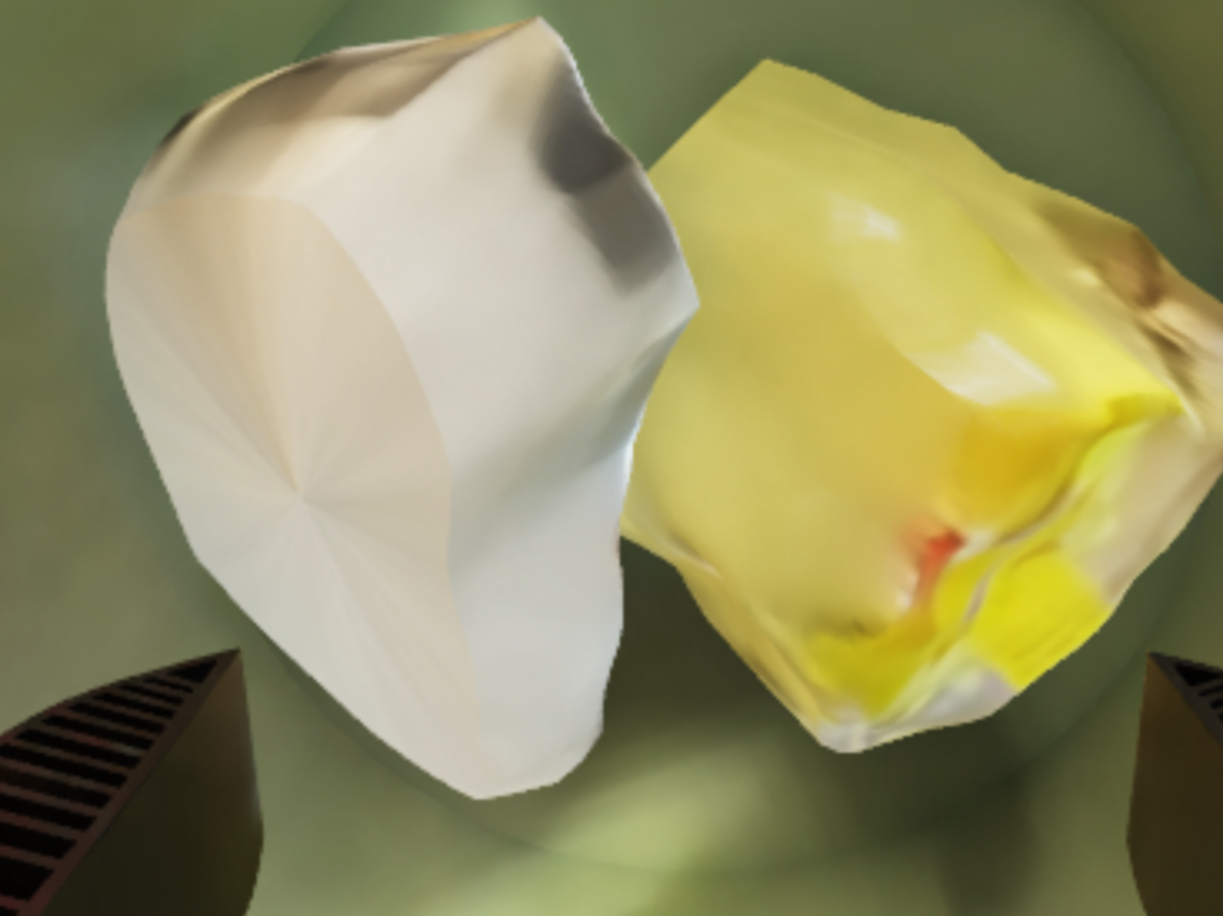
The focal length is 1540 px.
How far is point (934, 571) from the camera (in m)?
0.260
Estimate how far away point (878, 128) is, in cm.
26.7
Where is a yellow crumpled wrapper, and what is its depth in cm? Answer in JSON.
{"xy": [1038, 364], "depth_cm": 24.3}
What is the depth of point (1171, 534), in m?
0.283
